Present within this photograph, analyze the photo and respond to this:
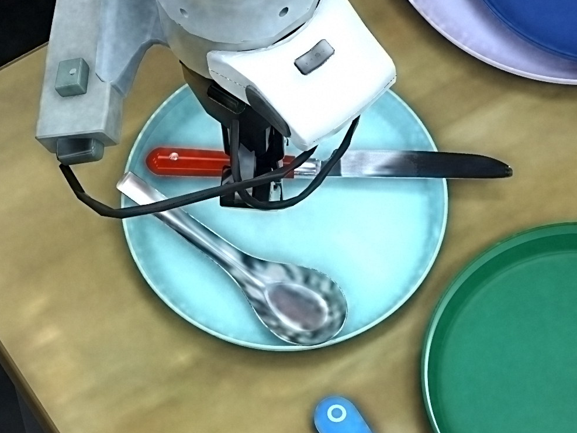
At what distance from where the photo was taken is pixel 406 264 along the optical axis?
1.491m

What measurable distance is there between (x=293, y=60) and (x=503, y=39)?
0.934 ft

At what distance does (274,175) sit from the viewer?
1.296m

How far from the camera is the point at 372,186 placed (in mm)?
1511

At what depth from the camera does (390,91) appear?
1.515 meters

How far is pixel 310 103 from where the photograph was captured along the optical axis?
4.247 feet

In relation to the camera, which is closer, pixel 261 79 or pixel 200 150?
pixel 261 79

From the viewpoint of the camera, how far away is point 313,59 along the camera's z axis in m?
1.297

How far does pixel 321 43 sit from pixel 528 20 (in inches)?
11.29

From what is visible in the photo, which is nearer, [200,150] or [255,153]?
[255,153]

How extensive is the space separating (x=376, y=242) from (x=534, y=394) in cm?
12.7

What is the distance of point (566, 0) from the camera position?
156.1 centimetres

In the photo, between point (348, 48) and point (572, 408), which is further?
point (572, 408)

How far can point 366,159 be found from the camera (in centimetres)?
150.1

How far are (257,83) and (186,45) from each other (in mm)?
44

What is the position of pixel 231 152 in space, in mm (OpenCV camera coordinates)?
(-29, -33, 1331)

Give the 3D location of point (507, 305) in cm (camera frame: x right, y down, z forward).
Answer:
(12.4, 5.1, 148.1)
